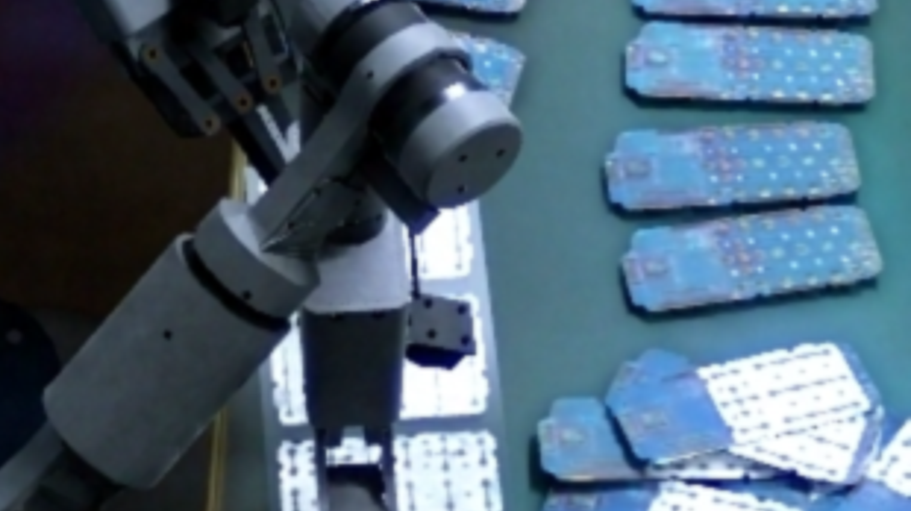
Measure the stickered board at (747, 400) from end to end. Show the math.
Physical span ≈ 12.3 cm
Endpoints: (623, 429), (866, 373)
Span in the image = √((866 − 623)² + (429 − 373)²) = 249 px
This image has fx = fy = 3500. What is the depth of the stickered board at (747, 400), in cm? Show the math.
Distance = focal length × physical span ÷ span in the image = 3500 × 12.3 ÷ 249 = 172.9 cm
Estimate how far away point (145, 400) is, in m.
1.342
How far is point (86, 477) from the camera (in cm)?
137.9
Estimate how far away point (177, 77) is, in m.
1.650
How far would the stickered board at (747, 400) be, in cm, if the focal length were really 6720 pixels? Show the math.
Distance = focal length × physical span ÷ span in the image = 6720 × 12.3 ÷ 249 = 332.0 cm
